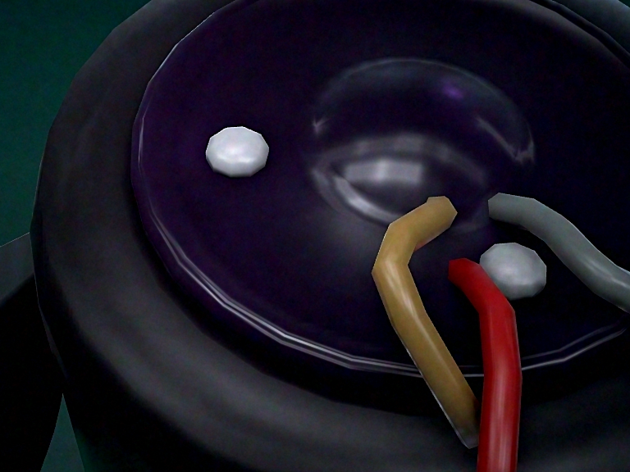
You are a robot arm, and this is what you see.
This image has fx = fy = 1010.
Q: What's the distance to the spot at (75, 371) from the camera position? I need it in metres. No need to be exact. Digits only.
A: 0.07
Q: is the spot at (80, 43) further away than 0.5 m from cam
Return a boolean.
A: False
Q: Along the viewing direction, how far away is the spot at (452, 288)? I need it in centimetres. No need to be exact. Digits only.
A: 7
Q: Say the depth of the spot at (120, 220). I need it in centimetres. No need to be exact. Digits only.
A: 8
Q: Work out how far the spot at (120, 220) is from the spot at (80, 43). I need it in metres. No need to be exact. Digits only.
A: 0.18
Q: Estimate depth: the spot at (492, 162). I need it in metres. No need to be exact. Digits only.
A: 0.08
